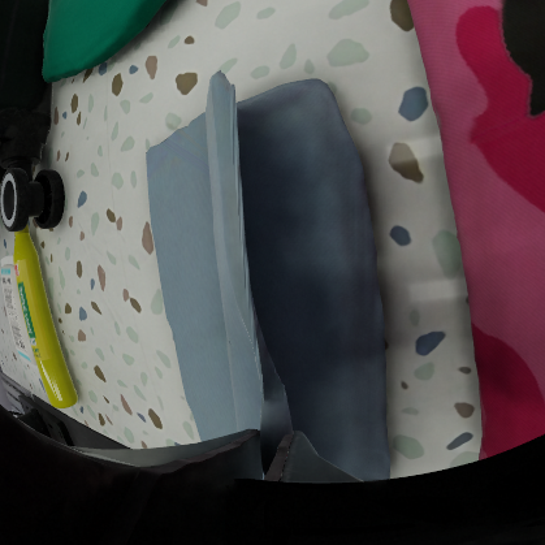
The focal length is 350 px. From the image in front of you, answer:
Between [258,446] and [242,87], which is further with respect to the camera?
[242,87]

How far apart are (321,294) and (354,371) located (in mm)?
39

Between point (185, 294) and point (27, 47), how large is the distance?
301mm

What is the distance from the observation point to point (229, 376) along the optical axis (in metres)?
0.164

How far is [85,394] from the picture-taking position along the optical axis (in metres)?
0.325

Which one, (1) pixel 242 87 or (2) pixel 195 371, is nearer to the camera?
(1) pixel 242 87

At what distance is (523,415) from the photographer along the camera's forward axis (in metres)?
0.090

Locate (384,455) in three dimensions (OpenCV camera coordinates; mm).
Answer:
(53, 95, 154)

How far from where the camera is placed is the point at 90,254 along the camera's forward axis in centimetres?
26.0

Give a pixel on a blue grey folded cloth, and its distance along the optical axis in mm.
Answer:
(243, 268), 102 mm

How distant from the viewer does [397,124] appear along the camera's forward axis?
12.8 cm

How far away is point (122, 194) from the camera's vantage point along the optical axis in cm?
22.4

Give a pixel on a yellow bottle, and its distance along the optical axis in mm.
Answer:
(59,372), 311 mm

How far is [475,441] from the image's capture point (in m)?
0.136

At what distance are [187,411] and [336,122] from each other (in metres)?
0.210

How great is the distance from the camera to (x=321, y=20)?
0.438ft

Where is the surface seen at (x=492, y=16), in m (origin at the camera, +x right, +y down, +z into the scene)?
(0.063, -0.075, 0.066)

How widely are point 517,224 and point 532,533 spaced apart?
7.14 inches

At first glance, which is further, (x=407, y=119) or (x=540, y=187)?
(x=407, y=119)
